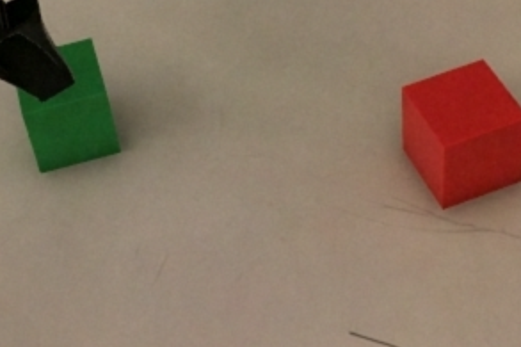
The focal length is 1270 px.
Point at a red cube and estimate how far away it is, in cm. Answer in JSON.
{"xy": [457, 125], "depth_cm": 66.8}
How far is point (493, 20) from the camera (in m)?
0.795
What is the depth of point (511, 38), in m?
0.782
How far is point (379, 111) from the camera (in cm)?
75.2
